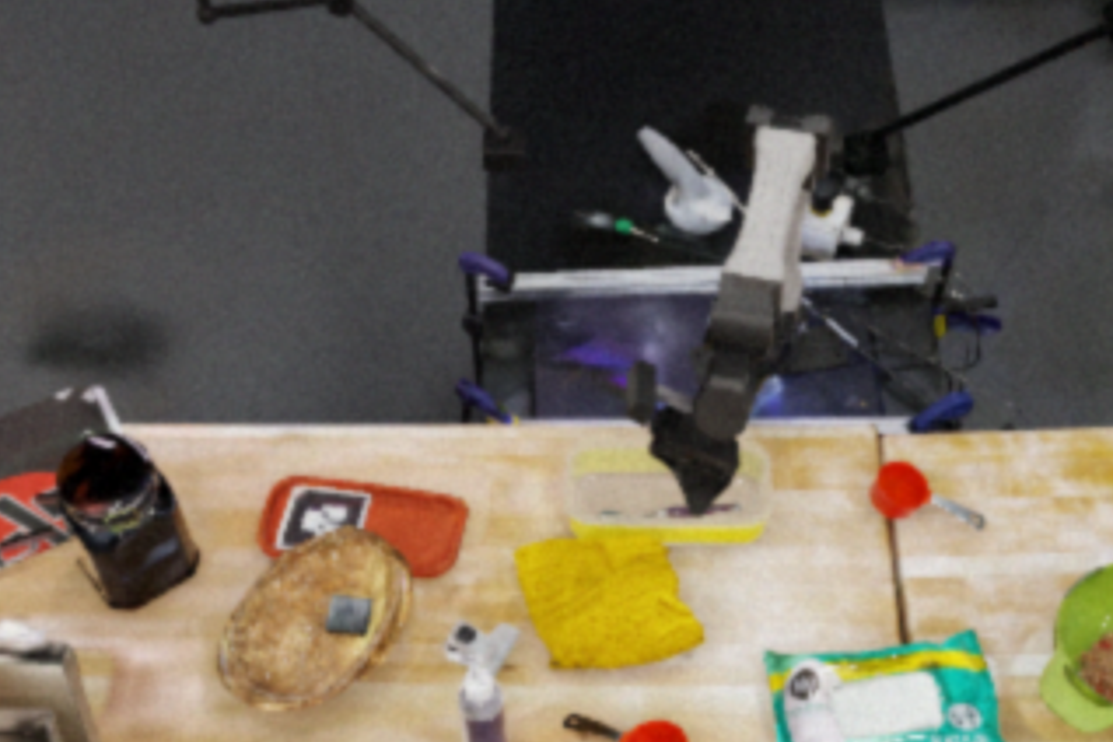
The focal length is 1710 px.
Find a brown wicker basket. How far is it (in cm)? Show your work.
Position in the image: (386, 582)
Opposite edges: (265, 696), (365, 528)
Apparent span = √((365 - 265)² + (696 - 528)²) = 196 px
Actual span ≈ 22.1 cm
Depth = focal length × actual span / apparent span = 1710 × 22.1 / 196 = 192.8 cm
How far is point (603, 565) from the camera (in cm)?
195.6
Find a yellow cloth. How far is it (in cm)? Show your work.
Position in the image: (593, 589)
Opposite edges: (532, 618), (678, 581)
Apparent span = √((678 - 532)² + (618 - 581)²) = 151 px
Actual span ≈ 16.9 cm
Depth = focal length × actual span / apparent span = 1710 × 16.9 / 151 = 191.4 cm
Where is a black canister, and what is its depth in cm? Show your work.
Position in the image: (96, 498)
Opposite edges: (80, 435), (160, 596)
Apparent span = √((160 - 80)² + (596 - 435)²) = 180 px
Actual span ≈ 21.2 cm
Depth = focal length × actual span / apparent span = 1710 × 21.2 / 180 = 201.4 cm
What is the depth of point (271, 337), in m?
3.53
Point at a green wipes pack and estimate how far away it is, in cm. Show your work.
Position in the image: (925, 691)
Opposite edges: (777, 723), (997, 700)
Apparent span = √((997 - 777)² + (723 - 700)²) = 221 px
Actual span ≈ 23.3 cm
Depth = focal length × actual span / apparent span = 1710 × 23.3 / 221 = 180.3 cm
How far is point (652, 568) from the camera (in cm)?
189.6
